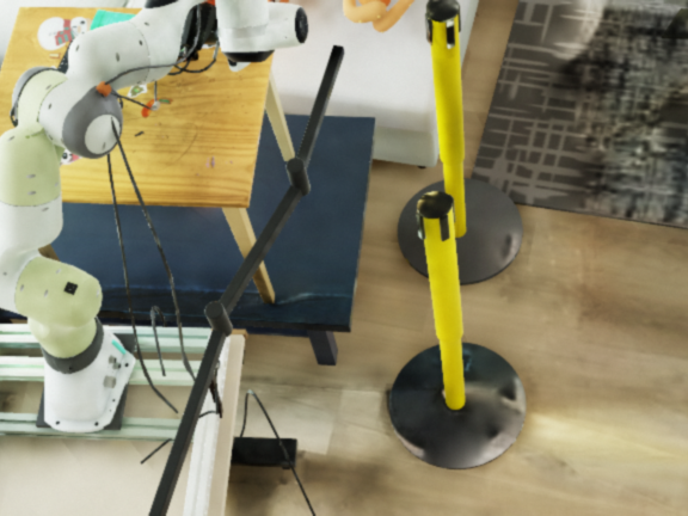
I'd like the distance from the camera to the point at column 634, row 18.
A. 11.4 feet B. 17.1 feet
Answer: A
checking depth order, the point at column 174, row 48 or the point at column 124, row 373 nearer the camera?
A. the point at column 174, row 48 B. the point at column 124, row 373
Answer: A
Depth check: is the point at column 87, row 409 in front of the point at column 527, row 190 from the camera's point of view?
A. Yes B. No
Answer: A
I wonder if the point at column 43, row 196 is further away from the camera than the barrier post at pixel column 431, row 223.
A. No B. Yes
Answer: A
